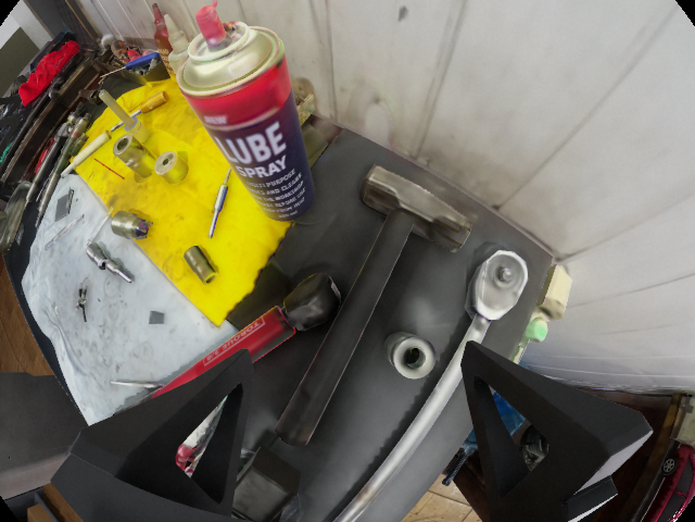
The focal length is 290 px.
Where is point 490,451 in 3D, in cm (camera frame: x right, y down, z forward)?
(5.0, 6.7, 7.7)

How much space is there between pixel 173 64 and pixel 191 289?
277 millimetres

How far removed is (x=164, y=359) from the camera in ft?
0.779

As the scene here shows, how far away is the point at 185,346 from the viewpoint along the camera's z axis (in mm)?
241

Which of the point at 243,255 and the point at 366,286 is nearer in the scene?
the point at 366,286

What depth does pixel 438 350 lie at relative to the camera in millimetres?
248

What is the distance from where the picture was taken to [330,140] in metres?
0.307

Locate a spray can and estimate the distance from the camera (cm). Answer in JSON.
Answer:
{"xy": [232, 76], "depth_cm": 10.4}

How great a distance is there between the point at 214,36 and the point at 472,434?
1.128 meters

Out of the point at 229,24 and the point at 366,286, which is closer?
the point at 229,24

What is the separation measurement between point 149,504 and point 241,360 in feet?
0.238

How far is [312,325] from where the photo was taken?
9.16 inches

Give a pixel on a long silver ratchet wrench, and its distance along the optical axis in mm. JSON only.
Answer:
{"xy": [502, 273], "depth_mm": 222}

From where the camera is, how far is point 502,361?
8.1 centimetres

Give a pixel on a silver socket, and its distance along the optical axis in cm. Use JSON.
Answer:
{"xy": [421, 353], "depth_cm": 20.2}

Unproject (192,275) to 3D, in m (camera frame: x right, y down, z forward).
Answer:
(-0.152, 0.014, 0.255)

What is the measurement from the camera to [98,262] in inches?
9.59

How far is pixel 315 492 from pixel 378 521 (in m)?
0.074

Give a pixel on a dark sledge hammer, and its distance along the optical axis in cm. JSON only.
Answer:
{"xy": [413, 201], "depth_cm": 22.8}

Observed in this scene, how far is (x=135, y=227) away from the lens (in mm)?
245

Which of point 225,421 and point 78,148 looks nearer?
point 225,421
